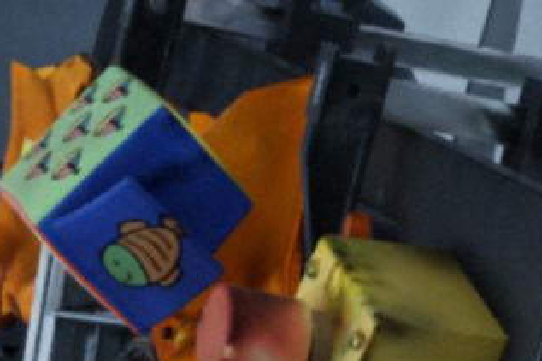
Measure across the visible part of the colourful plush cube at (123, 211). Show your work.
Physical span ≈ 8.1 cm
Edges: (66, 269), (198, 137)
Apparent span = √((198 - 66)² + (269 - 137)²) = 187 px
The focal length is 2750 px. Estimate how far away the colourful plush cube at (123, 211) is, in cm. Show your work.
Distance = focal length · physical span / apparent span = 2750 · 8.1 / 187 = 119.1 cm
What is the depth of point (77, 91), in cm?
149.6
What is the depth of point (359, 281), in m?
1.042
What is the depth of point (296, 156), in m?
1.208
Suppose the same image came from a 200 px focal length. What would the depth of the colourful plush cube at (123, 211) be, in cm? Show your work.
Distance = focal length · physical span / apparent span = 200 · 8.1 / 187 = 8.7 cm
